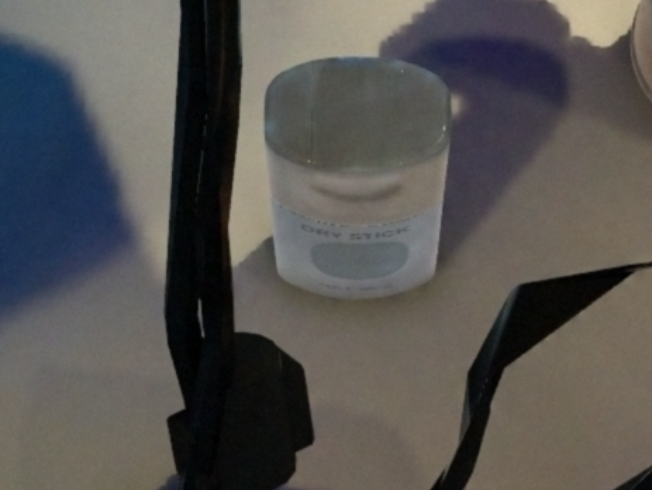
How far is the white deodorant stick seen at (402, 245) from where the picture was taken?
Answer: About 747 millimeters
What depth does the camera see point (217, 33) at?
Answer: About 363 millimeters
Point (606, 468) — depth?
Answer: About 781 millimeters
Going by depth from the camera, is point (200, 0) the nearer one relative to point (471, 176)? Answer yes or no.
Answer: Yes
